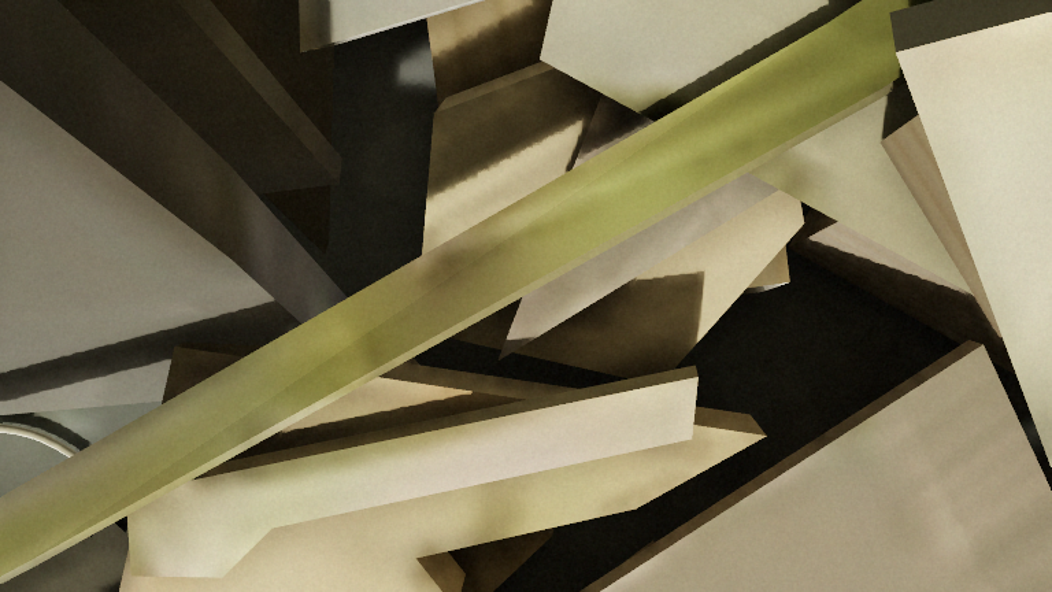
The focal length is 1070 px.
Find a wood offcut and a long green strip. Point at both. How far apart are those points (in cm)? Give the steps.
Wood offcut: pixel (229, 502), depth ≈ 14.8 cm
Long green strip: pixel (521, 258), depth ≈ 13.2 cm
Difference across the image ≈ 5.2 cm
Depth difference = 14.8 - 13.2 = 1.6 cm
Straight-line distance = √(difference across the image² + depth difference²) = √(5.2² + 1.6²) = 5.4 cm
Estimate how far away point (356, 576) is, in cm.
15.1
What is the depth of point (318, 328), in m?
0.135
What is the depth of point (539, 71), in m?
0.157
